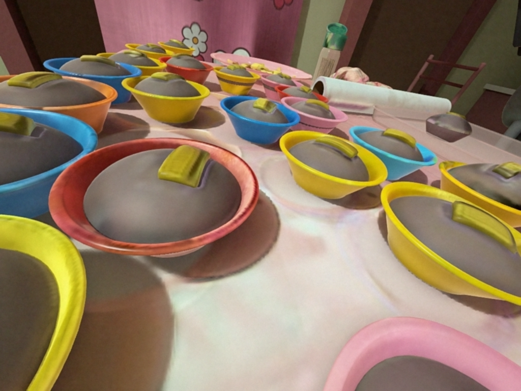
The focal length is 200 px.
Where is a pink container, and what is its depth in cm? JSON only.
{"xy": [406, 342], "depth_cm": 5.8}
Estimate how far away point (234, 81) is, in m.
0.303
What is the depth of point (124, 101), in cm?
21.3
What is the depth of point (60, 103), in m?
0.124
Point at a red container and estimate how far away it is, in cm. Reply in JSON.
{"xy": [95, 195], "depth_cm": 7.3}
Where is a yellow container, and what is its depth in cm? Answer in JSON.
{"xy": [310, 178], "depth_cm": 12.9}
